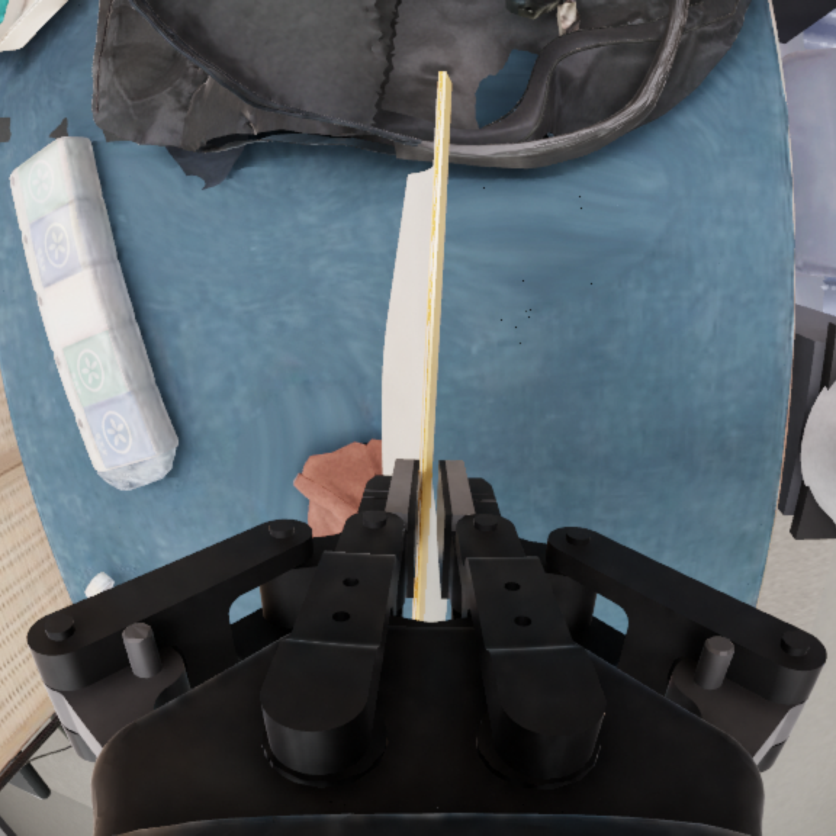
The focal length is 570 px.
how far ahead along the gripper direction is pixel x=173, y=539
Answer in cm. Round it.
around 30 cm
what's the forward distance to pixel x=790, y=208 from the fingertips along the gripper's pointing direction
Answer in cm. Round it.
around 20 cm
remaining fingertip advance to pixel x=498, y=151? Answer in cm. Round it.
around 20 cm
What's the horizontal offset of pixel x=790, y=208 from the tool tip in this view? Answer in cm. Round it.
right: 25 cm
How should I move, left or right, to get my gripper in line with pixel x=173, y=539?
left
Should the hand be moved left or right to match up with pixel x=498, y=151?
right
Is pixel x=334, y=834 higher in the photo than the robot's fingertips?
no
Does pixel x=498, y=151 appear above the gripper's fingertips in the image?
yes
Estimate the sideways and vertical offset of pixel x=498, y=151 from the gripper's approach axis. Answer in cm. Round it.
right: 4 cm, up: 13 cm
